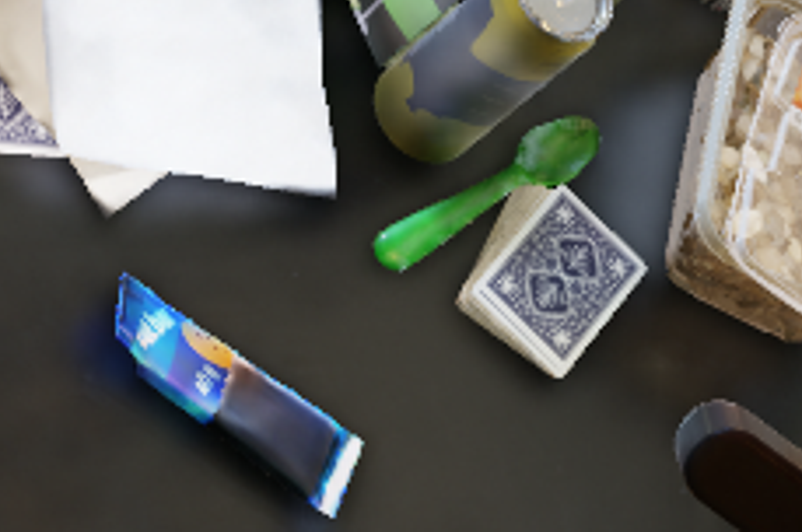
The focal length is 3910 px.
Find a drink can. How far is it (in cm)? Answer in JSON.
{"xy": [488, 75], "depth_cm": 191.2}
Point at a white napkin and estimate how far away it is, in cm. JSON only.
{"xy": [222, 68], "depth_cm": 195.5}
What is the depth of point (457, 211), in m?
1.977
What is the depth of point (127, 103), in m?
1.917
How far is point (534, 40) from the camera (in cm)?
188.0
